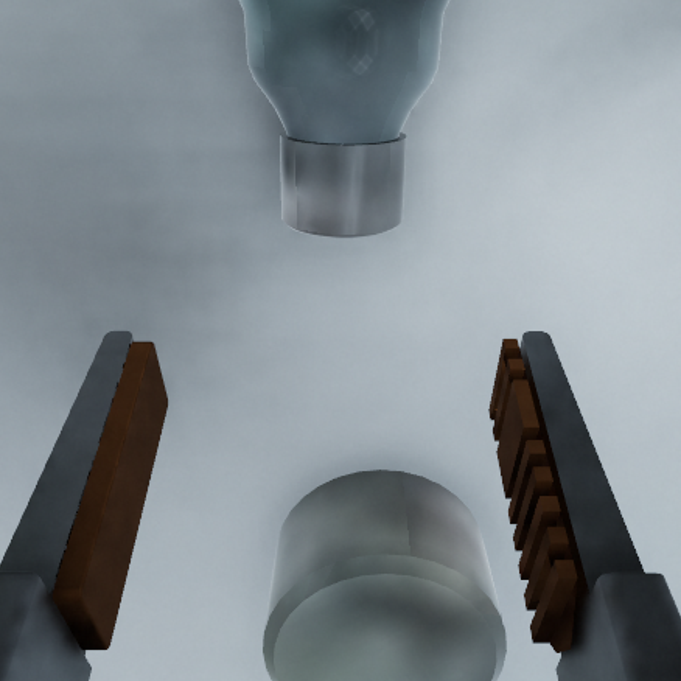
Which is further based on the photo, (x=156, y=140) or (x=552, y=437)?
(x=156, y=140)

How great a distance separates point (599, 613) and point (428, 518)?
0.366 ft

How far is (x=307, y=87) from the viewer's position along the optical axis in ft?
0.415

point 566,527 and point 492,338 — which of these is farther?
point 492,338

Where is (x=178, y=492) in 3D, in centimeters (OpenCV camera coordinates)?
(-4.6, 4.3, 20.8)

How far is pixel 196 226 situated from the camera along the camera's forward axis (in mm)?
175

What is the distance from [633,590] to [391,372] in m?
0.121

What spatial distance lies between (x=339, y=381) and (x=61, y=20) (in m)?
0.108

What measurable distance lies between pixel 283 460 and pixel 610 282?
99mm

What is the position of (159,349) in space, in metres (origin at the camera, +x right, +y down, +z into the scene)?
(-0.047, 0.002, 0.189)

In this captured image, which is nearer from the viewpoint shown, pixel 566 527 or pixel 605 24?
pixel 566 527

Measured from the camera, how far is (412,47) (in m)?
0.125

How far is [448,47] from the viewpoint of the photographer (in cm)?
15.6

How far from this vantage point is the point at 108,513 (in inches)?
3.39

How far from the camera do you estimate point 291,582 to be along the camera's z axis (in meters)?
0.176

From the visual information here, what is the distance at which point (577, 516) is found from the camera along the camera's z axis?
0.273ft

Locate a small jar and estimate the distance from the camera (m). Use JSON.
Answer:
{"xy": [394, 613], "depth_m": 0.173}

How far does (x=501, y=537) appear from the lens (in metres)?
0.213
